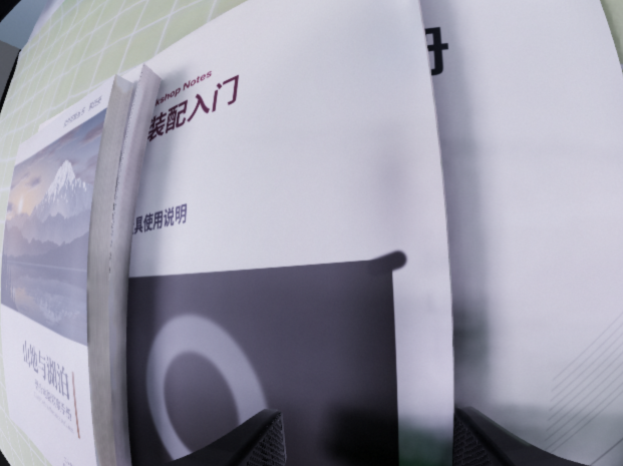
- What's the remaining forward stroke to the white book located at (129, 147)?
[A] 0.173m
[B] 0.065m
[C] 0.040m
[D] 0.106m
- [B] 0.065m
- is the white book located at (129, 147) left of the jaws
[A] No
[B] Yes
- [B] Yes
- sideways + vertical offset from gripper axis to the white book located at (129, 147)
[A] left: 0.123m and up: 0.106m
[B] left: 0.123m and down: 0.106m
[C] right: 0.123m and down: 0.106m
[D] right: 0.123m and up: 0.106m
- [A] left: 0.123m and up: 0.106m
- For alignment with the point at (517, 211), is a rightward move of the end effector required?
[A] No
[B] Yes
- [B] Yes
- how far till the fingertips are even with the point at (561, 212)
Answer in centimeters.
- 0.6cm
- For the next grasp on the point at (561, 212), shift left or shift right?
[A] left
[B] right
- [B] right
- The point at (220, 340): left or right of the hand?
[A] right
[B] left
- [B] left
